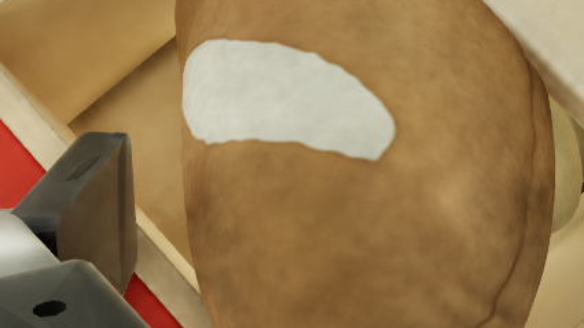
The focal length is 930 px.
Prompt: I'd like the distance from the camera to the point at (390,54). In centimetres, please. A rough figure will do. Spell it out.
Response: thirteen centimetres

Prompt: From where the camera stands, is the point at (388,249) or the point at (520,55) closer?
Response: the point at (388,249)

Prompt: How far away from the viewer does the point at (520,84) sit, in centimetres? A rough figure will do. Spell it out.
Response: fourteen centimetres

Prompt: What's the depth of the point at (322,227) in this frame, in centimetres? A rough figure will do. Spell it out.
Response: twelve centimetres

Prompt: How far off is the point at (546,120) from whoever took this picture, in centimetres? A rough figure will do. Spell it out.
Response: fourteen centimetres

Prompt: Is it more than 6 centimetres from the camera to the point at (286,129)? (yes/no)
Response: yes

